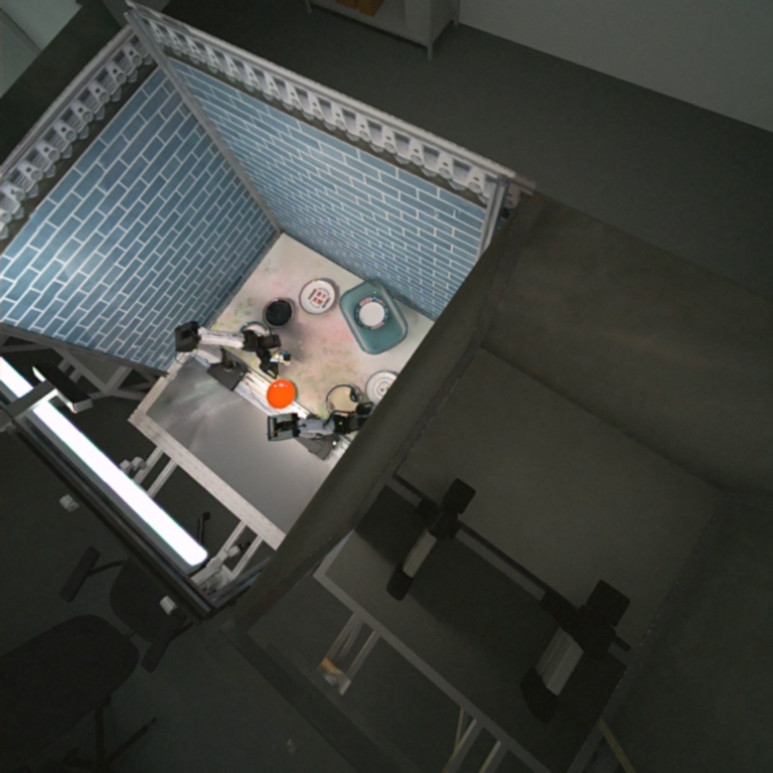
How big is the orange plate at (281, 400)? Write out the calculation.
Real size ≈ 15.3 cm
Opposite edges: (280, 379), (280, 409)
Apparent size = 409 − 379 = 30 px
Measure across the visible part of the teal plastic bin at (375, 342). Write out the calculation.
Real size ≈ 25.3 cm
Opposite edges: (350, 330), (396, 304)
Apparent size = √((396 − 350)² + (330 − 304)²) = 53 px
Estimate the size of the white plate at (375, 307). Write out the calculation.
Real size ≈ 17.8 cm
Opposite edges: (353, 313), (388, 313)
Apparent size = 388 − 353 = 35 px
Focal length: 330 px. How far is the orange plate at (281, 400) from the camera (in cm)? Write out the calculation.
Distance = focal length × real size ÷ apparent size = 330 × 15.3 ÷ 30 = 168.3 cm
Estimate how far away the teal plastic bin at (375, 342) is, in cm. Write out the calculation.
Distance = focal length × real size ÷ apparent size = 330 × 25.3 ÷ 53 = 157.5 cm
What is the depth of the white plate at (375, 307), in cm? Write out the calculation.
Distance = focal length × real size ÷ apparent size = 330 × 17.8 ÷ 35 = 167.8 cm
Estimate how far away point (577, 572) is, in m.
1.34
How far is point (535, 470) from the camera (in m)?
1.44
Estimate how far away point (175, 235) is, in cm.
141.9
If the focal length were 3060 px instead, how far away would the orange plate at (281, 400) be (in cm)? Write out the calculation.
Distance = focal length × real size ÷ apparent size = 3060 × 15.3 ÷ 30 = 1560.6 cm
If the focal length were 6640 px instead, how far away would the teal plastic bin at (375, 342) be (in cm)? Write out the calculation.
Distance = focal length × real size ÷ apparent size = 6640 × 25.3 ÷ 53 = 3169.7 cm
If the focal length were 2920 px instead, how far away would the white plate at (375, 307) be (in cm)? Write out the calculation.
Distance = focal length × real size ÷ apparent size = 2920 × 17.8 ÷ 35 = 1485.0 cm
